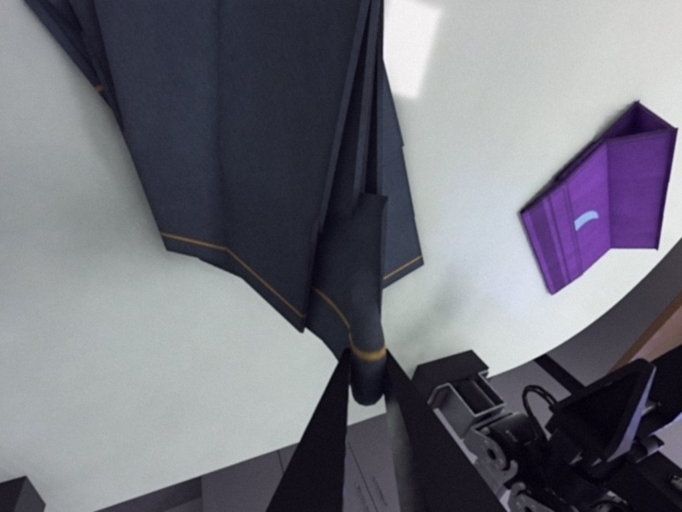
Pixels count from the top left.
how far between the surface at (61, 293) and the purple cloth at (634, 190)
Report lengths in mm. Digits only. -> 627
how far between the surface at (271, 65) and the surface at (445, 311)
Report lengths in mm. Digits only. -> 395
how far between the surface at (77, 419) and the surface at (597, 116)
Report lengths in mm. Digits only. -> 622
how far between the surface at (565, 445) and the surface at (244, 479)
Report lengths in mm. Digits only. -> 1791
Guess how far the purple cloth at (634, 190) is from the lens. Report lengths in mm. Digits only. -> 401
Pick the nearer of the surface at (61, 293) and the surface at (565, 445). -> surface at (61, 293)
